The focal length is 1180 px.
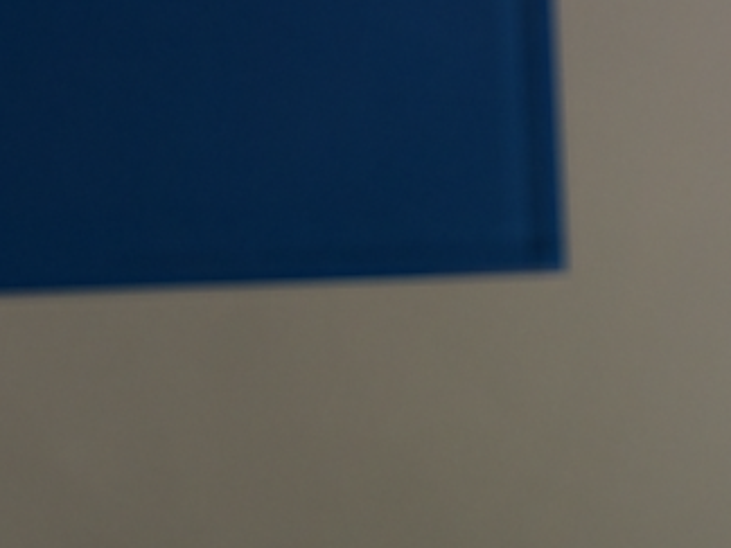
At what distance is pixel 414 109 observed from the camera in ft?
0.219

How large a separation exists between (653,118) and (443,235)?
13mm

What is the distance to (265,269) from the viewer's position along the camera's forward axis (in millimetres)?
70

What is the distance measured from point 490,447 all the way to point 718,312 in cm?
1.5

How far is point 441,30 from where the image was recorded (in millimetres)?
66

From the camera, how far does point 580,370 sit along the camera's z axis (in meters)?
0.065

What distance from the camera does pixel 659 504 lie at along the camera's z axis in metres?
0.065

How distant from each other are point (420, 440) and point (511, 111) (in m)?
0.019

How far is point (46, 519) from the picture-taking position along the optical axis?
2.93 inches

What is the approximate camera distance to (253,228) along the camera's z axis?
7.0 centimetres

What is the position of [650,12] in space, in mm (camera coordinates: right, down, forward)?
(16, -14, 63)

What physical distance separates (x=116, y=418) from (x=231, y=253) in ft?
0.040

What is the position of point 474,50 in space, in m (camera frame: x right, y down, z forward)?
(0.006, -0.013, 0.066)

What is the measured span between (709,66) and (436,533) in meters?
0.030

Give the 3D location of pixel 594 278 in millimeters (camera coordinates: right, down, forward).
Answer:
(13, 0, 65)

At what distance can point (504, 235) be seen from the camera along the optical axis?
0.216ft

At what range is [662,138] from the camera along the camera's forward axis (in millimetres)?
63
